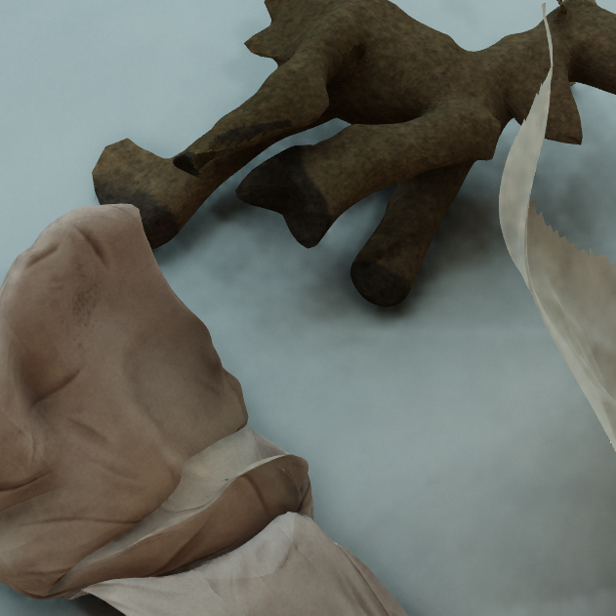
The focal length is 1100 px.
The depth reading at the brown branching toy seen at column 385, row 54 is 44.5 cm.
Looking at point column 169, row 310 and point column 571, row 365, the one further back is point column 169, row 310.
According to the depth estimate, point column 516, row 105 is 45.5 cm from the camera.
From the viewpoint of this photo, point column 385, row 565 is 40.7 cm away.
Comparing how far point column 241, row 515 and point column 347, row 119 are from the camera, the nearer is point column 241, row 515.
